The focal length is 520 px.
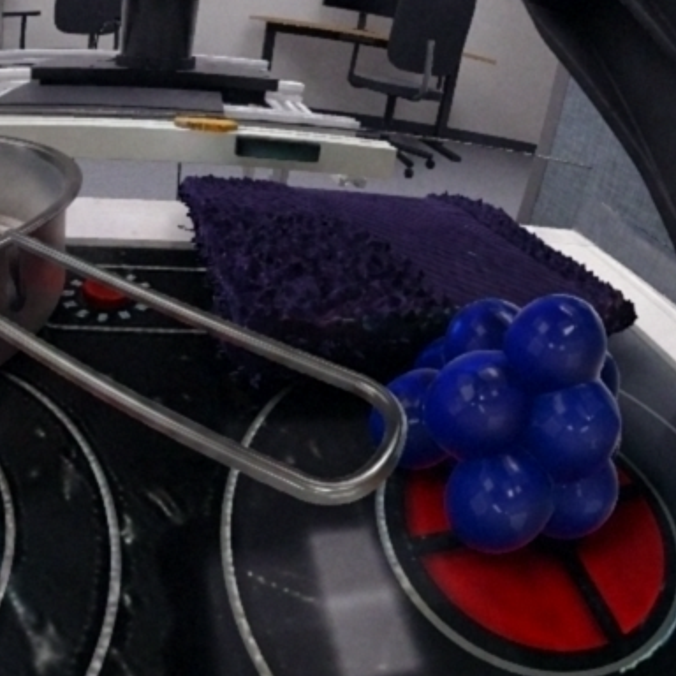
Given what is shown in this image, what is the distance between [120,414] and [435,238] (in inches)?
3.78

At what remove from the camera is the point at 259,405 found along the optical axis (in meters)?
0.094

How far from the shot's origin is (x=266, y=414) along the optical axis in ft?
0.303

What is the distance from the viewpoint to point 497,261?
0.447 feet

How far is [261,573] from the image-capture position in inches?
2.60

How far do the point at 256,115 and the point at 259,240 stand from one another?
10.16 inches

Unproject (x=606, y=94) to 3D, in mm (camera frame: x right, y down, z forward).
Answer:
(63, -53, 100)

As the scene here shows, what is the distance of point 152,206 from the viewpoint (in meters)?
0.171

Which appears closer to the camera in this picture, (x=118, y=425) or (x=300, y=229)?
(x=118, y=425)

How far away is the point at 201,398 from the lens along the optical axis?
0.092m

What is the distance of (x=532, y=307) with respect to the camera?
75mm

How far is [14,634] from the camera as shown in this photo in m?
0.048

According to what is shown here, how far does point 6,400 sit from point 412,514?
0.237 ft

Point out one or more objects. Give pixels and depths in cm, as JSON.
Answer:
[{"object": "blue grape bunch toy", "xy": [536, 402], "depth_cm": 7.3}]

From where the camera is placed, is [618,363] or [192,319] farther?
[618,363]

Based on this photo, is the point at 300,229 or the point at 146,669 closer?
the point at 146,669

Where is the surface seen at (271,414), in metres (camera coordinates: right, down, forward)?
(-0.012, 0.014, 0.093)
